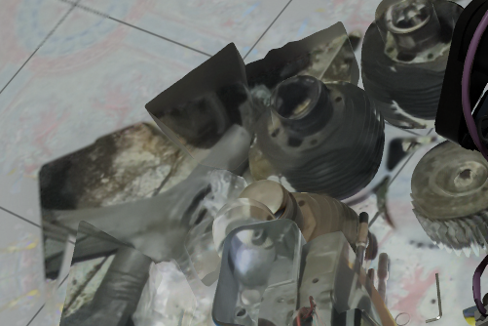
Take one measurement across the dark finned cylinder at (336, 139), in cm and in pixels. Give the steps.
True size ≈ 14.9 cm
Opposite edges: (255, 125), (383, 148)
Apparent size = √((383 − 255)² + (148 − 125)²) = 130 px
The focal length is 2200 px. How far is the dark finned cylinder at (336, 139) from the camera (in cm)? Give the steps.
Distance = focal length × true size ÷ apparent size = 2200 × 14.9 ÷ 130 = 252.2 cm
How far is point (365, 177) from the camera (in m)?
2.432
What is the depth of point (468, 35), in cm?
178.6
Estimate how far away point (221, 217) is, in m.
2.167
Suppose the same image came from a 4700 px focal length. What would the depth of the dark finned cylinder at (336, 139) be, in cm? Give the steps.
Distance = focal length × true size ÷ apparent size = 4700 × 14.9 ÷ 130 = 538.7 cm
